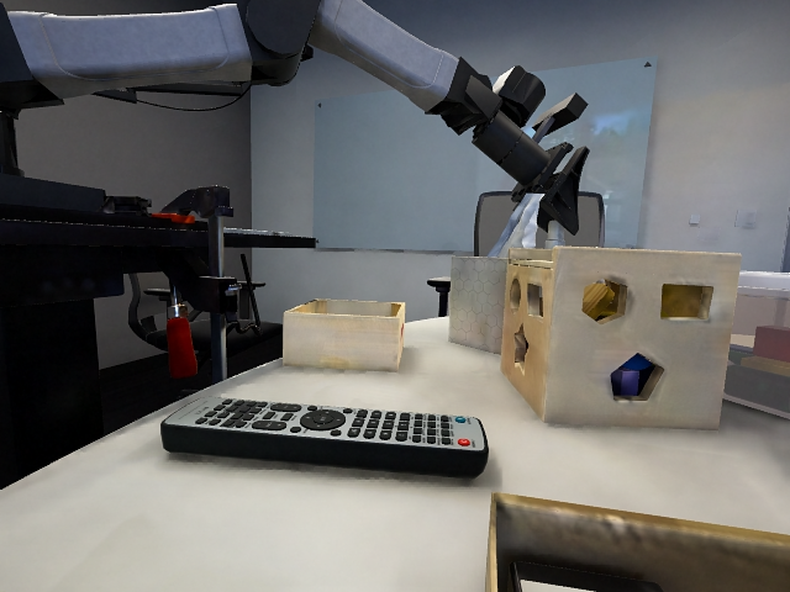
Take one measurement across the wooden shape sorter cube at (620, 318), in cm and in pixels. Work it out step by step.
Physical size ≈ 14.1 cm
Opposite edges: (616, 426), (623, 249)
Apparent size = √((623 − 616)² + (426 − 249)²) = 177 px
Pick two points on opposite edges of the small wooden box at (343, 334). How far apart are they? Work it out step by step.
Physical size ≈ 14.0 cm
Opposite edges: (282, 332), (403, 337)
Apparent size = √((403 − 282)² + (337 − 332)²) = 121 px
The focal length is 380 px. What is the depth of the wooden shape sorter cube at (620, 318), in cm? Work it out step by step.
Distance from the camera = focal length × physical size / apparent size = 380 × 14.1 / 177 = 30.3 cm
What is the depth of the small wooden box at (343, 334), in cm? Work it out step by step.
Distance from the camera = focal length × physical size / apparent size = 380 × 14.0 / 121 = 44.0 cm
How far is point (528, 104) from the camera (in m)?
0.544
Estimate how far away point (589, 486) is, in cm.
22.3
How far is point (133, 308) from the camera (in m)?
1.648
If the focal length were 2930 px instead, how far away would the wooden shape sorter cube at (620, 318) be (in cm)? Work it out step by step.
Distance from the camera = focal length × physical size / apparent size = 2930 × 14.1 / 177 = 233.4 cm
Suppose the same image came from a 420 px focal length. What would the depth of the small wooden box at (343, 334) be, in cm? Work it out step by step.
Distance from the camera = focal length × physical size / apparent size = 420 × 14.0 / 121 = 48.6 cm
